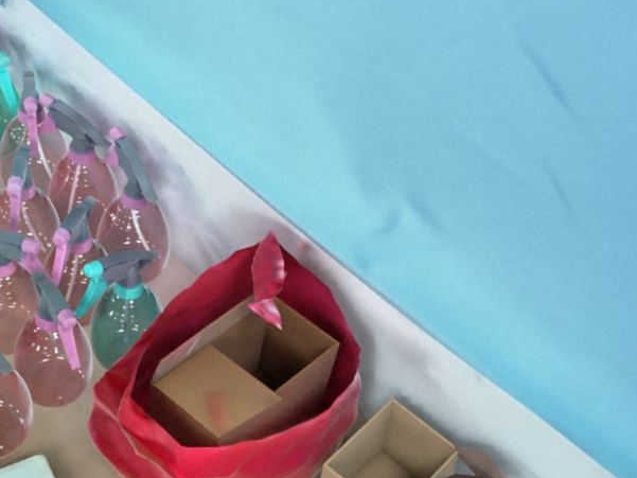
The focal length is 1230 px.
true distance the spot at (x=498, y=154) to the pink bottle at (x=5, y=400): 55cm
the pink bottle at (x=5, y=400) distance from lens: 123cm
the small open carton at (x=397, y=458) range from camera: 134cm
